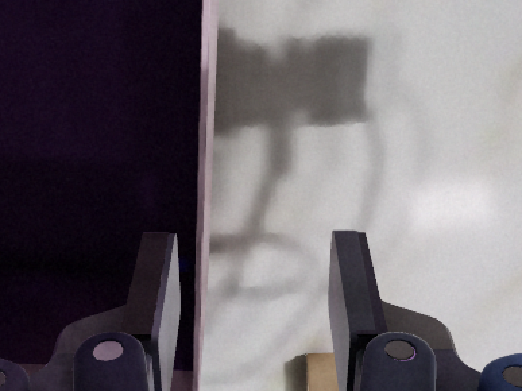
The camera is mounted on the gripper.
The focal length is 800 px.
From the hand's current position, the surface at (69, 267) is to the left.
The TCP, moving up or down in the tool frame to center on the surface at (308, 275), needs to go 7 centimeters down.
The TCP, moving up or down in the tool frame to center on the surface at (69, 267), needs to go 7 centimeters down.
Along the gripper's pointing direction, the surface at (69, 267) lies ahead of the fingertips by 9 centimeters.
